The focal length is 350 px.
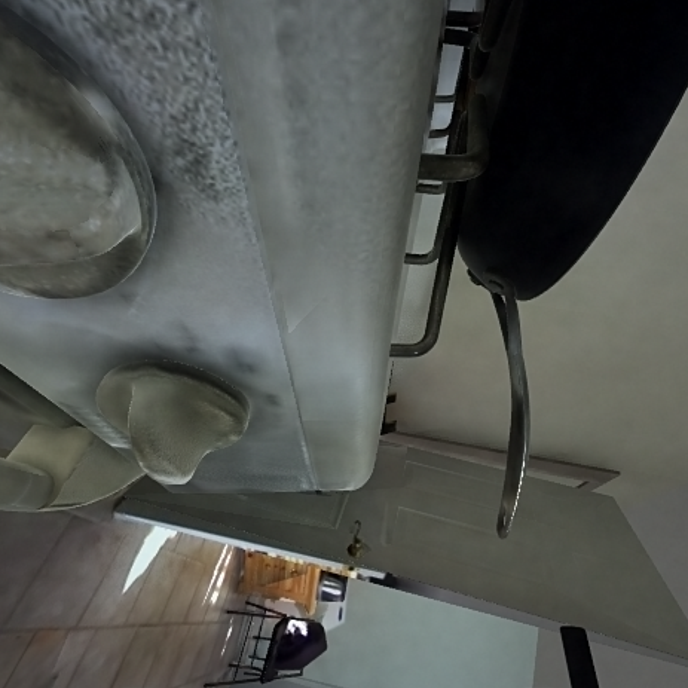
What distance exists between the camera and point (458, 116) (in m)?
0.338

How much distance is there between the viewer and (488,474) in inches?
63.66

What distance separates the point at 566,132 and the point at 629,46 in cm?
2.2

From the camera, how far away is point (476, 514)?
1.364 m

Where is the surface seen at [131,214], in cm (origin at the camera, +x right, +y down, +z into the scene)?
(-3.9, -2.3, 7.2)

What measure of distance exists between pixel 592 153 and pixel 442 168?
0.047 metres

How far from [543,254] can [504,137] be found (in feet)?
0.151

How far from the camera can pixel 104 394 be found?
12.7cm

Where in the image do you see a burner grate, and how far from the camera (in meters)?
[464, 164], 0.124 meters

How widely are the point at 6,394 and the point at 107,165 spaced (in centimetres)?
14.5

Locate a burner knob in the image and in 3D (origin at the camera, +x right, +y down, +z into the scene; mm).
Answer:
(159,406), at (-58, 22, 116)

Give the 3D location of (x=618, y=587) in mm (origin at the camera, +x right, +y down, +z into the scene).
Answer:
(991, 881, 1101)

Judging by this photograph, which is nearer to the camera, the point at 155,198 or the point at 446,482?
the point at 155,198

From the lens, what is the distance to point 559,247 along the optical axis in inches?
5.49

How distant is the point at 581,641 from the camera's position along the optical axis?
0.321m

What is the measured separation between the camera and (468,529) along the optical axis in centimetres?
129.4

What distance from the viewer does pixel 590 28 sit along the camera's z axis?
0.107 meters

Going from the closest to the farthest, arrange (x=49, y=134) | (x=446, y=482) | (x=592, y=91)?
(x=49, y=134), (x=592, y=91), (x=446, y=482)

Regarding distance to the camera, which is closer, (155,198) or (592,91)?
(155,198)
